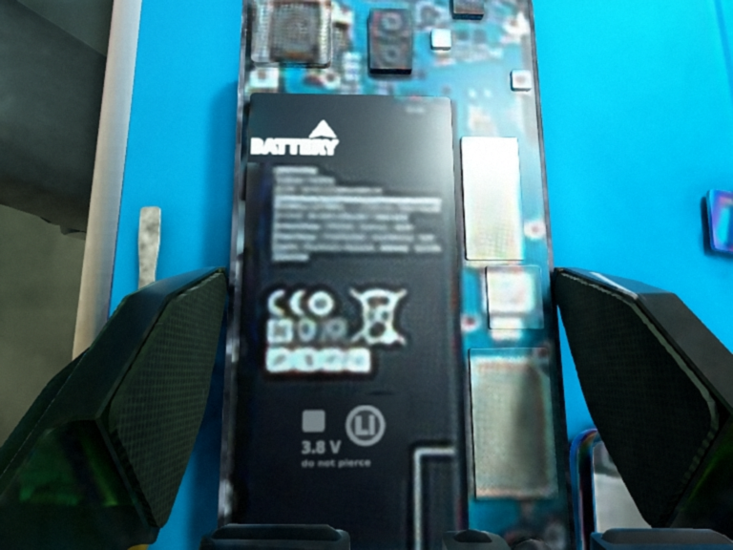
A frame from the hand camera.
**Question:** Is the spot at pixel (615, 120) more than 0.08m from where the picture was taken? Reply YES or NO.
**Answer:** YES.

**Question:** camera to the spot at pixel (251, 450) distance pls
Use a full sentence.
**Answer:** The estimated depth of the spot at pixel (251, 450) from the camera is 0.097m.

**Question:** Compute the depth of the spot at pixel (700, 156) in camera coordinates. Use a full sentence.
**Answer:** By my estimate, the spot at pixel (700, 156) is 0.146m from the camera.

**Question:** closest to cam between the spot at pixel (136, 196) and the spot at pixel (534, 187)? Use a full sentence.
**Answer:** Depth-wise, of the spot at pixel (136, 196) and the spot at pixel (534, 187), the nearer is the spot at pixel (534, 187).

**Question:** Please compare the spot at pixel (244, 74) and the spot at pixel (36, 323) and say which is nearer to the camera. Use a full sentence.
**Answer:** Of the spot at pixel (244, 74) and the spot at pixel (36, 323), the shallower in depth is the spot at pixel (244, 74).

